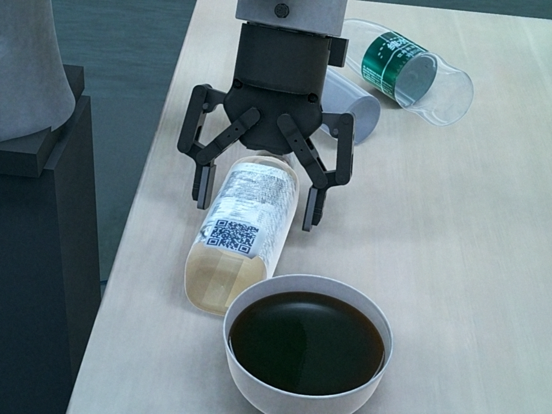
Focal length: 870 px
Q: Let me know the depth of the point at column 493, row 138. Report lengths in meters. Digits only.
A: 0.924
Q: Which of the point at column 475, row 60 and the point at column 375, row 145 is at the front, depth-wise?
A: point at column 375, row 145
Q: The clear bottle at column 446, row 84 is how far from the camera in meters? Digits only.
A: 0.887
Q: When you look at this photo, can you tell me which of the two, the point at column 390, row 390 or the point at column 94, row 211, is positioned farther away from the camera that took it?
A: point at column 94, row 211
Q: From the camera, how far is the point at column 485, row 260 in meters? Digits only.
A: 0.759
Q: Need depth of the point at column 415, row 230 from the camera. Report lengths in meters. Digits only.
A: 0.785
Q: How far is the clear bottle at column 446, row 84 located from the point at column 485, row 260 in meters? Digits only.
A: 0.213
